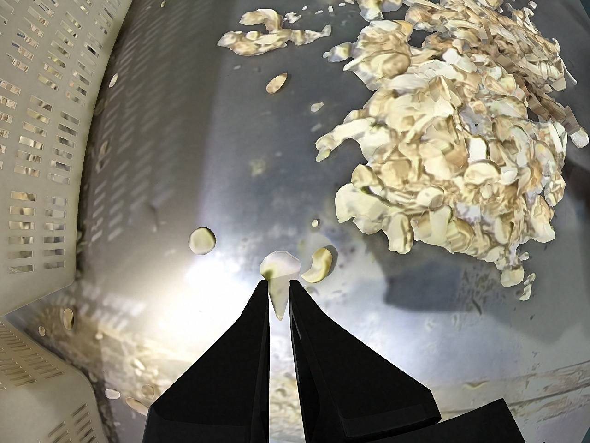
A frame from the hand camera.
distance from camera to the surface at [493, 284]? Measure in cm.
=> 16.7 cm
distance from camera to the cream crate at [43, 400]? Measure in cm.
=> 14.1 cm
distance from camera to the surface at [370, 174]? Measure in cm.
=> 18.0 cm
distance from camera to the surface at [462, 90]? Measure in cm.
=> 16.5 cm
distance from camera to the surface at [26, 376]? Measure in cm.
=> 15.9 cm
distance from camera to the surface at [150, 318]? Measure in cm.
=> 20.8 cm
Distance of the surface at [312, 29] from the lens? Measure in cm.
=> 19.9 cm
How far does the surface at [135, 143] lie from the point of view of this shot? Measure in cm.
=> 22.0 cm
